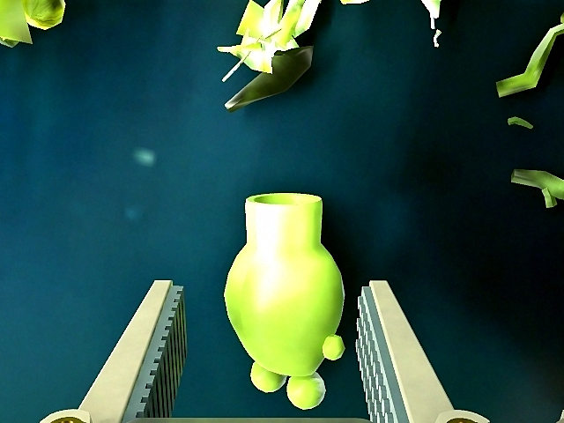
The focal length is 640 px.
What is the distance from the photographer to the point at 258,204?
0.538 feet

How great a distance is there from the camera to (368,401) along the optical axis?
138 millimetres

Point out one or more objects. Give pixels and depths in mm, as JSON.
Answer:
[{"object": "yellow-green scraps", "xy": [265, 41], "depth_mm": 162}, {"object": "green toy frog", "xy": [298, 303], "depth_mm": 160}]

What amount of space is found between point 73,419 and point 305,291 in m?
0.073

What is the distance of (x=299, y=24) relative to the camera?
161 mm

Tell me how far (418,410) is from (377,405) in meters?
0.017

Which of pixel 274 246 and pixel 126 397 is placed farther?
pixel 274 246

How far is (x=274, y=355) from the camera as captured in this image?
0.547ft

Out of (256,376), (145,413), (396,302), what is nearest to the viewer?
(145,413)

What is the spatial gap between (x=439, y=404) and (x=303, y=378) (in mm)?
65

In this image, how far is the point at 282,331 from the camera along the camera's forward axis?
162mm

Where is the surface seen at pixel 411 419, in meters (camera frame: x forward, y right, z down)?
(0.109, 0.022, 0.035)

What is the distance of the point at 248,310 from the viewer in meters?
0.163

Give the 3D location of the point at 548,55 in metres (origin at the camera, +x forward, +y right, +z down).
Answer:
(0.164, 0.068, -0.040)

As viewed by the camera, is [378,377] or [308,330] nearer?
[378,377]

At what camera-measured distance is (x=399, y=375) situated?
12.0 centimetres

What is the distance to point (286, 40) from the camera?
0.530 ft

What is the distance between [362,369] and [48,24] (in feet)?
0.349
